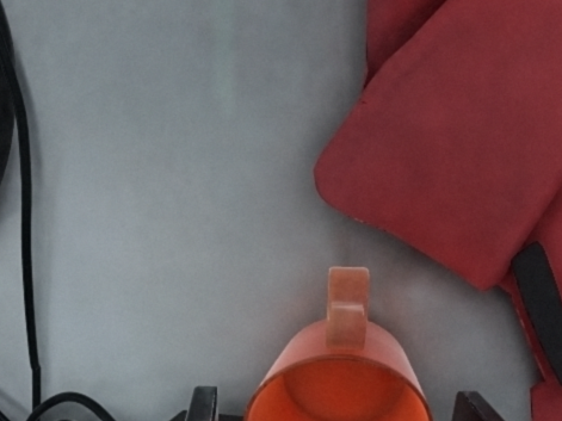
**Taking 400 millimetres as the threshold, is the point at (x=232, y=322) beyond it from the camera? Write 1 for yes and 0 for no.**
0

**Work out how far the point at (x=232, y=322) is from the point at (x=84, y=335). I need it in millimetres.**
62

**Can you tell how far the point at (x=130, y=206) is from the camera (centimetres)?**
18.4

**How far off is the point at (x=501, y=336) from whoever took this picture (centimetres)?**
17.6

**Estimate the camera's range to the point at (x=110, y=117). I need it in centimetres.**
17.7

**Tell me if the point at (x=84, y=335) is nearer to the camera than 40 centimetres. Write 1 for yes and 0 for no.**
1

